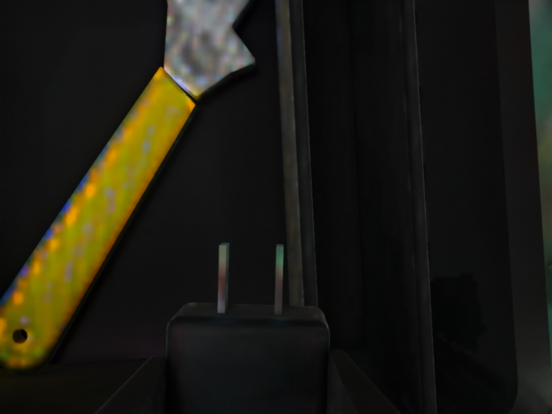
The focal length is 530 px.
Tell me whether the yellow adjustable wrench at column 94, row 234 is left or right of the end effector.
left
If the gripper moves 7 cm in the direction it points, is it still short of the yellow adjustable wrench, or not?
yes
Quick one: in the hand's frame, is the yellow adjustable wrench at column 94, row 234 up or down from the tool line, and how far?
down by 2.8 cm
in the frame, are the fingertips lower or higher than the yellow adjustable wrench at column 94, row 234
lower
